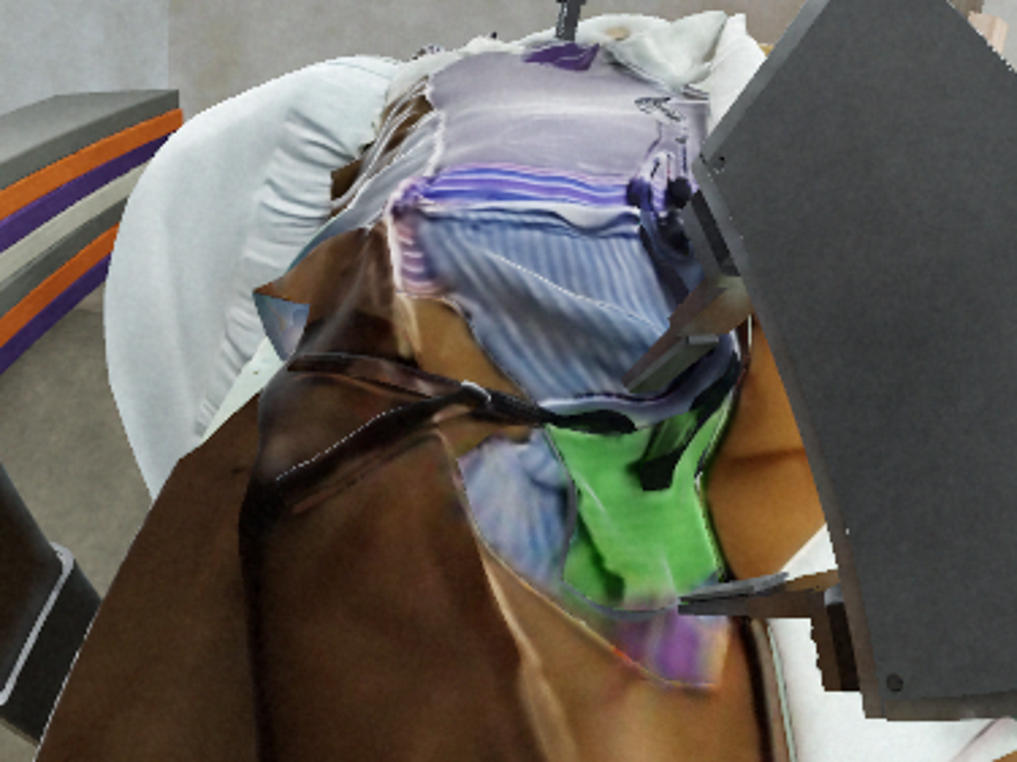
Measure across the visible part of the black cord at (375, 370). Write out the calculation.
Actual size ≈ 6.3 cm
Endpoints: (298, 357), (461, 386)
Apparent size = √((461 − 298)² + (386 − 357)²) = 166 px
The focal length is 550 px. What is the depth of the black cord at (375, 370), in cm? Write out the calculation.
Distance = focal length × actual size ÷ apparent size = 550 × 6.3 ÷ 166 = 20.9 cm
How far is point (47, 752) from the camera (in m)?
0.118
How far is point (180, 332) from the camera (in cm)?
64.0
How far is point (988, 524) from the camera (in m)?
0.063
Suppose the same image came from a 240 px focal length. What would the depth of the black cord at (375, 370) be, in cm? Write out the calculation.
Distance = focal length × actual size ÷ apparent size = 240 × 6.3 ÷ 166 = 9.1 cm
